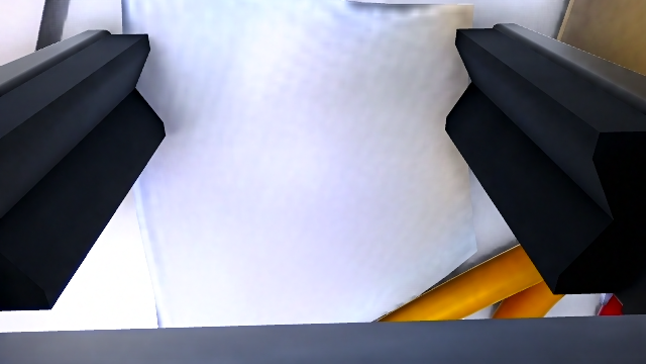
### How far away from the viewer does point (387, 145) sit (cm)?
10.7 centimetres.

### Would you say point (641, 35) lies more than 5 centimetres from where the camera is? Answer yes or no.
Yes.

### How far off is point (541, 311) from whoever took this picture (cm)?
12.2 centimetres.

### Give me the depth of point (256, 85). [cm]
10.0 centimetres.

